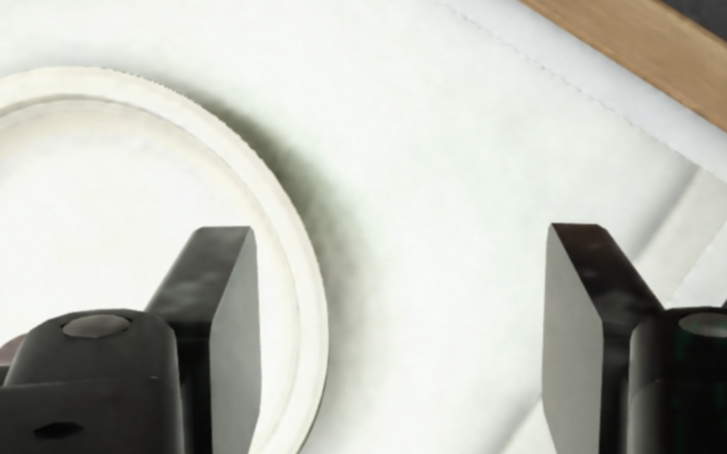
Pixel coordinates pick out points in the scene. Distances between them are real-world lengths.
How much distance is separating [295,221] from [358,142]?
50 mm

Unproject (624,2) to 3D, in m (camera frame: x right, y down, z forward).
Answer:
(0.065, -0.055, 0.299)

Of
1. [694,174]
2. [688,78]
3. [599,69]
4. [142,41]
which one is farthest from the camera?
[142,41]

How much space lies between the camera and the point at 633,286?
10.8 cm

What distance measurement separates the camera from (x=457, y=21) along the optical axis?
430 mm

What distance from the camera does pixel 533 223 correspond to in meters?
0.440

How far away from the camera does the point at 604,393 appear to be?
3.93 inches

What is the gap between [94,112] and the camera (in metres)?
0.428

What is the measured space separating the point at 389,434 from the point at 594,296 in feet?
1.211

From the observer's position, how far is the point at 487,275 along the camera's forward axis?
447 millimetres

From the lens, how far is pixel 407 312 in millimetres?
456

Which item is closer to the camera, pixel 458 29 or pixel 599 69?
pixel 599 69

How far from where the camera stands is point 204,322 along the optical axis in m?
0.100

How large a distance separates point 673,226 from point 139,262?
0.192 meters

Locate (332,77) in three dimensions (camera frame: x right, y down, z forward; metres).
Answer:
(-0.011, -0.054, 0.443)

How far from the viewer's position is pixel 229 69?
45.0 cm

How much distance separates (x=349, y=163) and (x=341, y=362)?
77 mm

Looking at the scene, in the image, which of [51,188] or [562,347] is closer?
[562,347]

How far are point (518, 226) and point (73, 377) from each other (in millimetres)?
369

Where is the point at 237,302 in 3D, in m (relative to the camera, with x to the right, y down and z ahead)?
(-0.012, 0.007, 0.118)

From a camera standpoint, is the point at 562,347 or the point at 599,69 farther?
the point at 599,69

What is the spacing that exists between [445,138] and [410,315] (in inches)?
2.69

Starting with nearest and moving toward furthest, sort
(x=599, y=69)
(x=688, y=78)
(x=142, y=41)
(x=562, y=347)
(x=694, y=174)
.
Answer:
(x=562, y=347), (x=688, y=78), (x=599, y=69), (x=694, y=174), (x=142, y=41)
